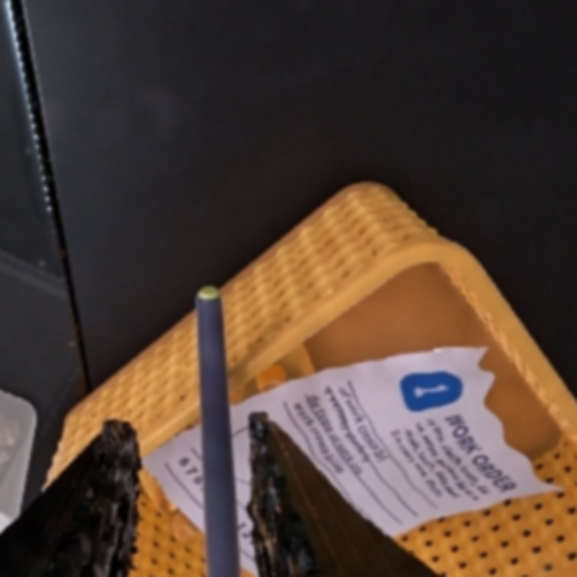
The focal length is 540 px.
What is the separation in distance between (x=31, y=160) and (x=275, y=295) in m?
0.071

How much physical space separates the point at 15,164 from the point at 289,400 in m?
0.096

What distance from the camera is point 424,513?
0.180m

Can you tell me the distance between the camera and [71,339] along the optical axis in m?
0.158

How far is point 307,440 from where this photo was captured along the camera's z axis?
0.520 ft

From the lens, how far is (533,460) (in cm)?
20.0

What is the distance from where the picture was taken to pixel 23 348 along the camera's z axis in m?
0.157

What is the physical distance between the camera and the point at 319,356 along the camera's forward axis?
17.1cm

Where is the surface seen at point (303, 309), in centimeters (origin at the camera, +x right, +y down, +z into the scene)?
(0.3, 0.5, 11.7)

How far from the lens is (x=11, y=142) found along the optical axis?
0.430 feet

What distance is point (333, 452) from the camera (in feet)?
0.530

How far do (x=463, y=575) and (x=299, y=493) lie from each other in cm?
15.1

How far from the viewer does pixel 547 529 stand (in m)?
0.181

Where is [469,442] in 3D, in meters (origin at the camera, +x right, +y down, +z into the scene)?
(0.051, 0.046, 0.163)

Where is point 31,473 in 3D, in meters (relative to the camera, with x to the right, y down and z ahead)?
(-0.091, 0.066, 0.179)
